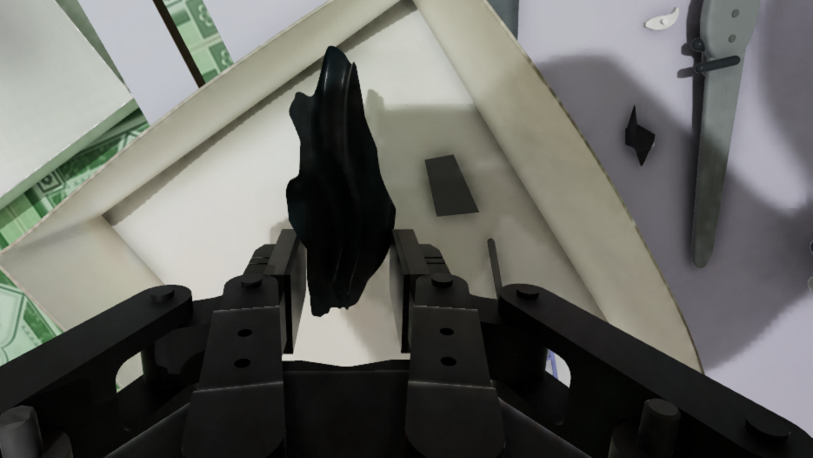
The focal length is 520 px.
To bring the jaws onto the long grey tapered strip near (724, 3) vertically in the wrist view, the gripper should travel 8.3 centimetres up.
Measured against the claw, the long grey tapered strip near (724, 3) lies right.
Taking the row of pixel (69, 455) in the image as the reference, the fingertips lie above it.
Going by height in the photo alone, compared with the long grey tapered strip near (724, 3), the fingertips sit lower.
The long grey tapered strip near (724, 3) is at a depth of 23.1 centimetres.
